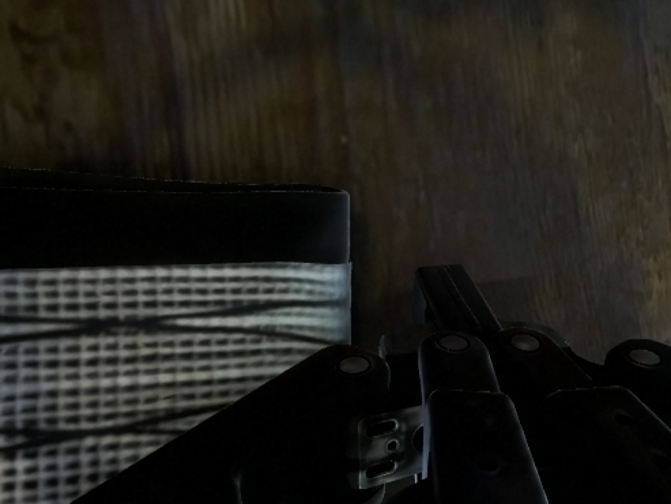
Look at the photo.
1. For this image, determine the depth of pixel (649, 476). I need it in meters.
about 0.084 meters
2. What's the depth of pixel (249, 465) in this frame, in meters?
about 0.094 meters
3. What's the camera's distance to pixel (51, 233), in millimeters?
about 126 millimeters
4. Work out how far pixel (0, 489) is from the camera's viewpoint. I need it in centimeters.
about 11.6 centimeters
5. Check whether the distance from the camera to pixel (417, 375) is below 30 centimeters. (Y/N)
Y
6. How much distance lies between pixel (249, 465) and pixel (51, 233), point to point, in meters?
about 0.060 meters
